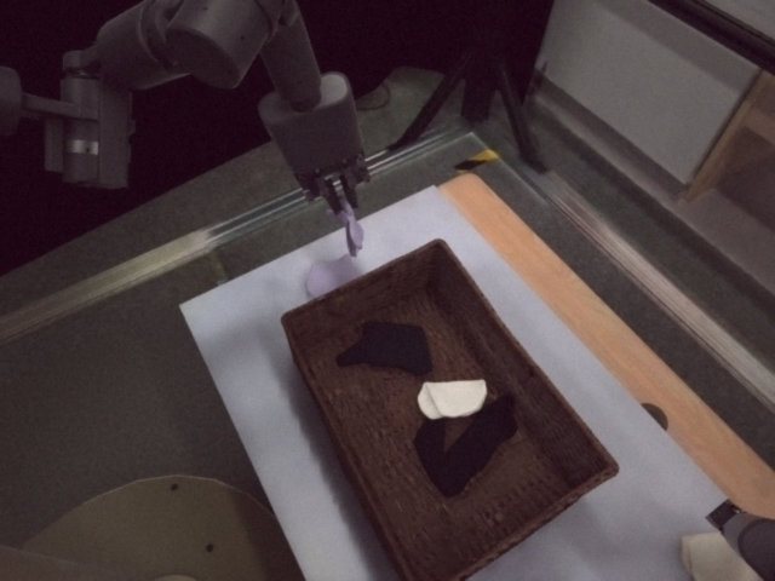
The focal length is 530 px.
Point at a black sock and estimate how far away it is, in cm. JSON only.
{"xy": [383, 338], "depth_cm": 79.8}
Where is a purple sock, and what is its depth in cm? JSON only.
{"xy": [352, 226], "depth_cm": 73.5}
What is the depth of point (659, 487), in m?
0.693
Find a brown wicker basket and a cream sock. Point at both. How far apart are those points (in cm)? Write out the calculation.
Brown wicker basket: pixel (547, 462), depth ≈ 70.8 cm
Cream sock: pixel (448, 404), depth ≈ 73.2 cm
Gap in the image plane ≈ 15.0 cm
Depth gap = 73.2 - 70.8 = 2.4 cm
Total distance = sqrt(gap in the image plane^2 + depth gap^2) = sqrt(15.0^2 + 2.4^2) = 15.2 cm
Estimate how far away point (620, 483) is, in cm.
69.6
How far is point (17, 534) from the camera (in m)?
1.245
